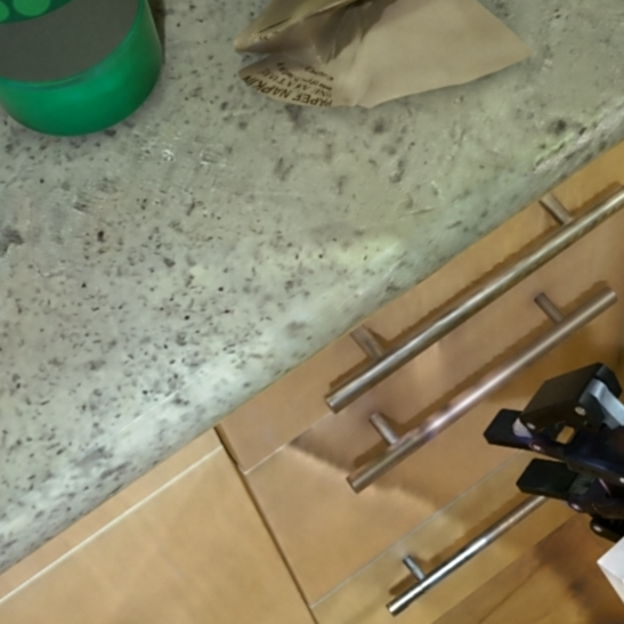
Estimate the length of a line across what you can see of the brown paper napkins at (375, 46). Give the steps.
True size ≈ 14.3 cm
Edges: (234, 46), (528, 46)
Apparent size = 528 - 234 = 294 px
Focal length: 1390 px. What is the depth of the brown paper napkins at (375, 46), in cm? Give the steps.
Depth = focal length * true size / apparent size = 1390 * 14.3 / 294 = 67.6 cm
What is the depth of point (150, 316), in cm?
63.9
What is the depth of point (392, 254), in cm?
64.8
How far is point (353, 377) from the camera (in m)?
0.717
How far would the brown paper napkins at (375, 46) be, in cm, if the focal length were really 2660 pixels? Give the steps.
Depth = focal length * true size / apparent size = 2660 * 14.3 / 294 = 129.4 cm
